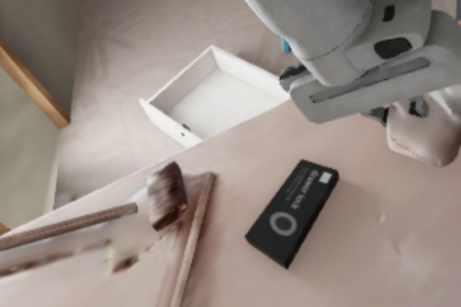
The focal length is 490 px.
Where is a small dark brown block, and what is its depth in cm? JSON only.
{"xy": [168, 203], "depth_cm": 71.5}
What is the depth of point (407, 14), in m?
0.46
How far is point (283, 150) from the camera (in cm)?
71.8
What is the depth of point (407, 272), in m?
0.56
